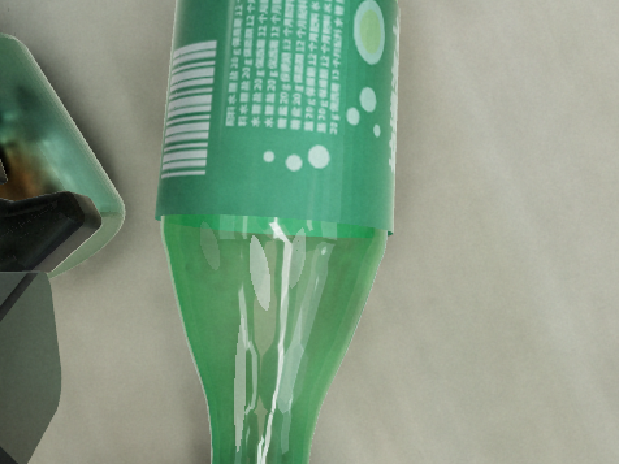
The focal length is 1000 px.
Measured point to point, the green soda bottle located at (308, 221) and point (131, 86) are 4 inches apart.
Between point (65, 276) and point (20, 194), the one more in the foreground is point (20, 194).
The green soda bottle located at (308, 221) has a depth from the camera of 9 inches.
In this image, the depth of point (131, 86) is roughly 12 inches.
